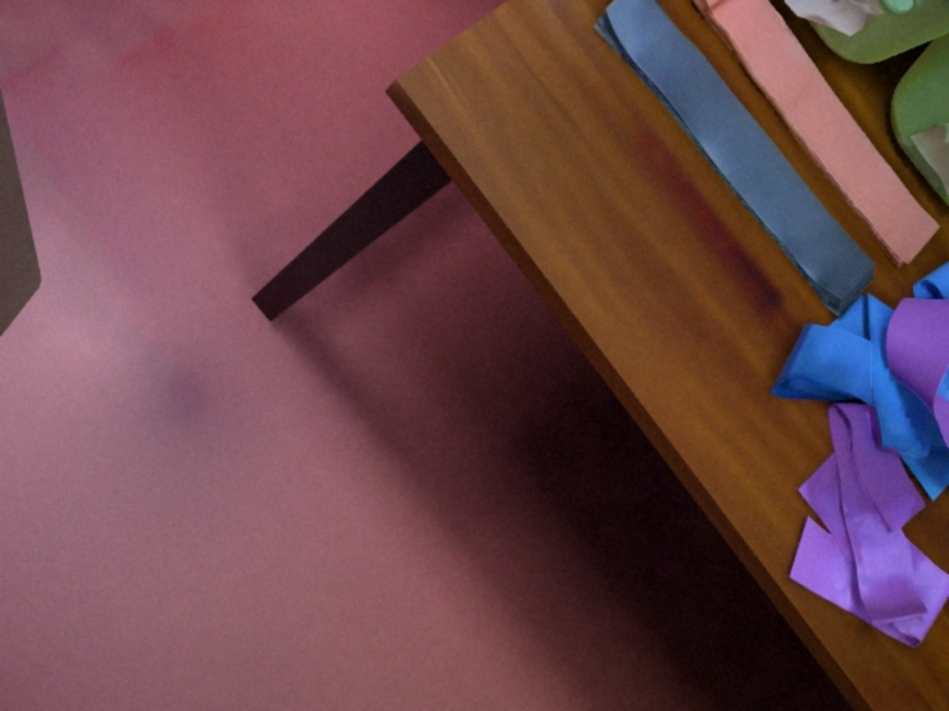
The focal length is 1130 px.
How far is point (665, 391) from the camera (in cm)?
84.1
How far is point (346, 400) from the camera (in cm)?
150.0
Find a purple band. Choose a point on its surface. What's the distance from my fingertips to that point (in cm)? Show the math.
Where the fingertips would meet: at (496, 116), depth: about 10.0 cm
Purple band: at (877, 533), depth: about 88.3 cm
Ahead = object depth - fingertip depth = 88.3 - 10.0 = 78.3 cm
Right of the fingertips: about 31.1 cm
Down from the fingertips: about 16.0 cm
Distance = sqrt(ahead^2 + right^2 + down^2) = sqrt(78.3^2 + 31.1^2 + 16.0^2) = 85.8 cm
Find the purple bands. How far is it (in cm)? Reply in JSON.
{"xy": [816, 565], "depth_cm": 86.7}
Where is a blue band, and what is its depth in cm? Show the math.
Pixel: (820, 363)
Opposite edges: (822, 399), (829, 327)
Size in the image = sqrt((829 - 822)^2 + (399 - 327)^2) = 72 px
Actual size: about 5.7 cm
Depth = focal length * actual size / size in the image = 1130 * 5.7 / 72 = 89.5 cm
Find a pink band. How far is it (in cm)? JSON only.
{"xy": [837, 148], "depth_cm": 92.8}
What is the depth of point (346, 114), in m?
1.56
